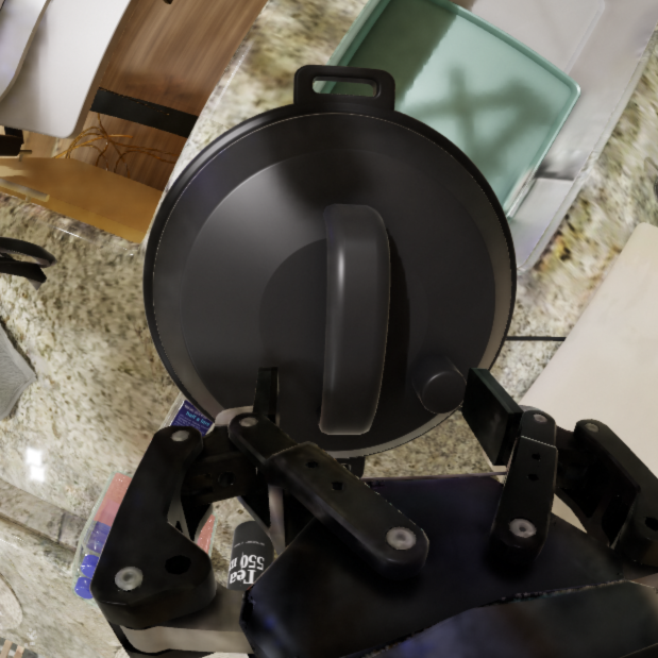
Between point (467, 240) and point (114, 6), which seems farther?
point (114, 6)

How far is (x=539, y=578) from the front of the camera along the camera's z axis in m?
0.063

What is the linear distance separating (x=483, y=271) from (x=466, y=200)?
0.045 meters

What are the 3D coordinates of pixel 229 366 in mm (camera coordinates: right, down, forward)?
(-62, 22, 255)

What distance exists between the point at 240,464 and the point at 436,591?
0.064 metres

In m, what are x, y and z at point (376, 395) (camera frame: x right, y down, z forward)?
(0.025, 0.034, 0.212)

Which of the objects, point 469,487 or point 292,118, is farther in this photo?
point 292,118

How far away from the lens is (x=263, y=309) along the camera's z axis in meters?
0.239

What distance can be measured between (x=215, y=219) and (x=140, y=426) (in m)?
0.420

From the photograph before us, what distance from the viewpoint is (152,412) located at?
0.535m

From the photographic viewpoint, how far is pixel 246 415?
0.374 feet

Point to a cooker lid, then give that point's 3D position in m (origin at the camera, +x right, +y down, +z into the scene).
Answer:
(369, 267), at (0.019, -0.029, 0.193)

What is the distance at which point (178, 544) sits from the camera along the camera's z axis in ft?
0.222

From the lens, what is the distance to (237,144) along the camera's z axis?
0.774ft

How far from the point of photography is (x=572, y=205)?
0.481 meters

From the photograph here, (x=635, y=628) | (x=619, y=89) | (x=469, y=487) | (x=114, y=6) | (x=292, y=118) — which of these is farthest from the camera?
(x=619, y=89)

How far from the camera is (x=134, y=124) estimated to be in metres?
1.137

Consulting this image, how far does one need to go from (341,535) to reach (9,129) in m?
0.645
